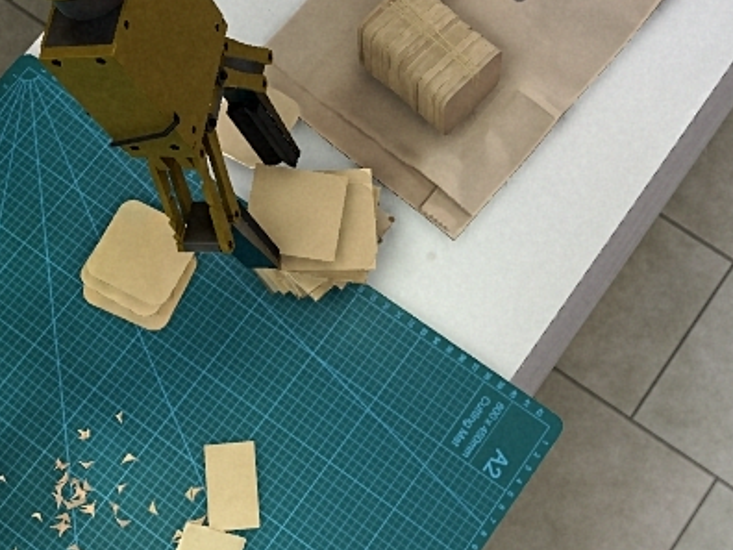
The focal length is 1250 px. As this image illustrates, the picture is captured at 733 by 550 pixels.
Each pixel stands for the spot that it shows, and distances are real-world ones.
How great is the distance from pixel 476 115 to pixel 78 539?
383mm

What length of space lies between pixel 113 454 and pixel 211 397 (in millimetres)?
71

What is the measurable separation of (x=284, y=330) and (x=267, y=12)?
233 millimetres

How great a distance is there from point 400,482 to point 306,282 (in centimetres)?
13.9

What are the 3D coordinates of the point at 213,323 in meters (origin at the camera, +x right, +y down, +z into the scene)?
(-0.100, 0.032, 0.815)

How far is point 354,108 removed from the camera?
859mm

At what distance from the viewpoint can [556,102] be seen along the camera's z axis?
85.6cm

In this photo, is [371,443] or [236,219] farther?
[371,443]

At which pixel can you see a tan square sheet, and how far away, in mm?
(306,206), 786 mm

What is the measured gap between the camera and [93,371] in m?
0.81

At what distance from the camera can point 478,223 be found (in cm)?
83.7

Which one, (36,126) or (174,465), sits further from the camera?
(36,126)

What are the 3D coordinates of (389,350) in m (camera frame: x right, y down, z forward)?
(0.015, 0.049, 0.808)

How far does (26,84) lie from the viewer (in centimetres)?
86.7

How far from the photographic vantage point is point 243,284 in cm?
82.3

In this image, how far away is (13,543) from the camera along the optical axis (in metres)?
0.77

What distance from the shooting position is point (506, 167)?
845 millimetres

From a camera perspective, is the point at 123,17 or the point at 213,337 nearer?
the point at 123,17
